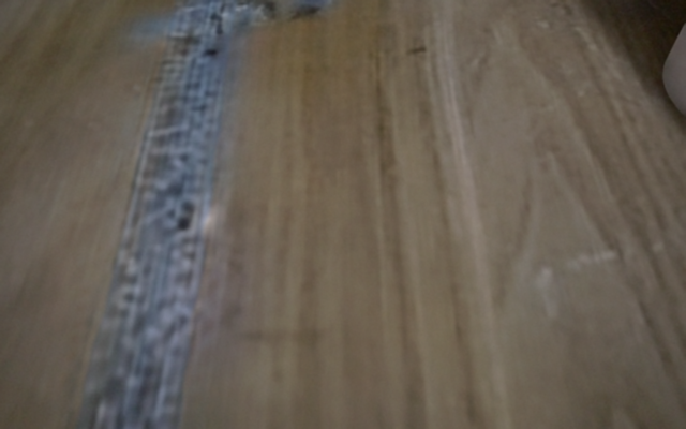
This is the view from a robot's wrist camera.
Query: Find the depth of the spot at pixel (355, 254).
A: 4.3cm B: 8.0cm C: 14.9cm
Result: C
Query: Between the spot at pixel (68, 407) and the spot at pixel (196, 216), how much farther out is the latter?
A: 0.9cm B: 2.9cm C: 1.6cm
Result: B
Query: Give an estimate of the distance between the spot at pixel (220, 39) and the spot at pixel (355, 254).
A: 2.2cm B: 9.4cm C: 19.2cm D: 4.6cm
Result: B
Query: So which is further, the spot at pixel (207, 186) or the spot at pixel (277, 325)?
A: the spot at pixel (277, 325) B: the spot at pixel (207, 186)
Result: B
